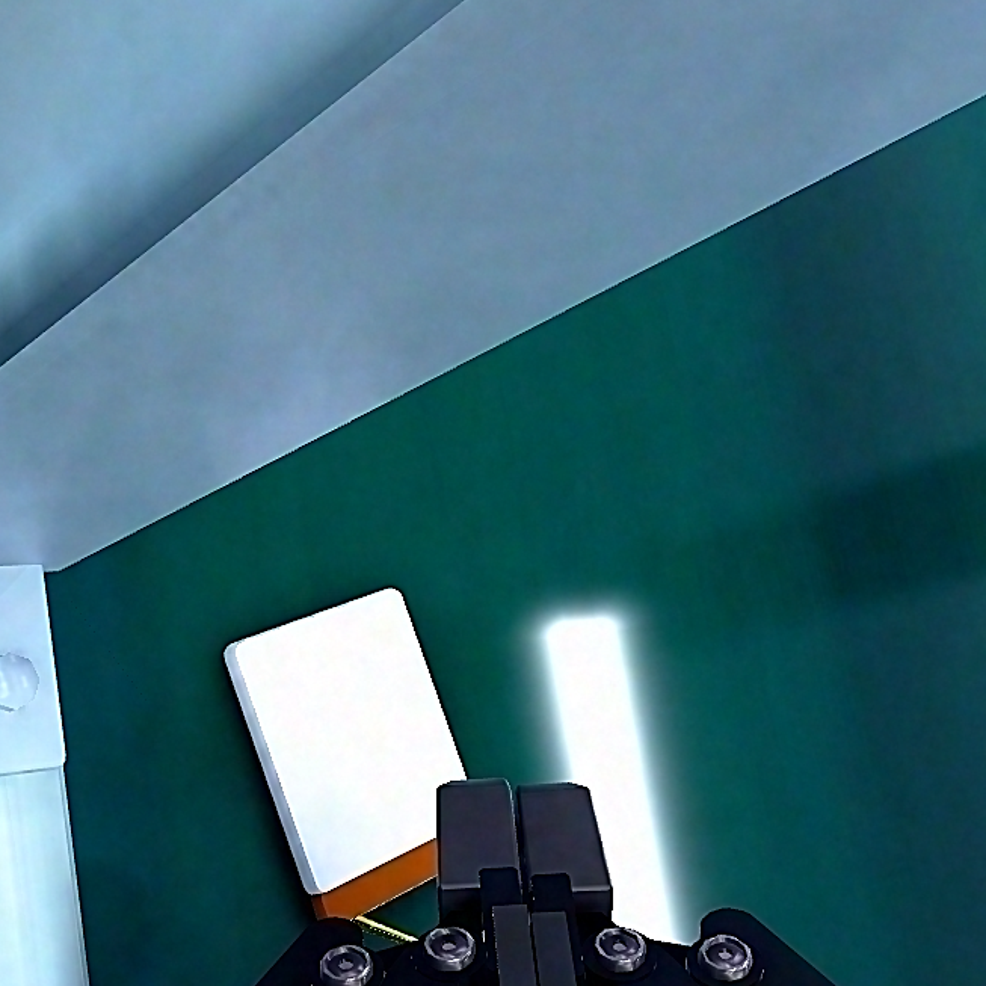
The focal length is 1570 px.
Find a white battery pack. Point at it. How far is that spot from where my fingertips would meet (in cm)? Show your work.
Where the fingertips would meet: at (508, 802), depth ≈ 18.4 cm
White battery pack: at (335, 696), depth ≈ 22.4 cm
Forward = object depth − fingertip depth = 22.4 − 18.4 = 4.0 cm
Right of the fingertips ≈ -2.3 cm
Down from the fingertips ≈ -0.8 cm
Distance = √(forward² + right² + down²) = √(4.0² + (-2.3)² + (-0.8)²) = 4.7 cm
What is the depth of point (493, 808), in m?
0.168
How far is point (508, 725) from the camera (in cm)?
24.9
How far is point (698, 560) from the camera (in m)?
0.286
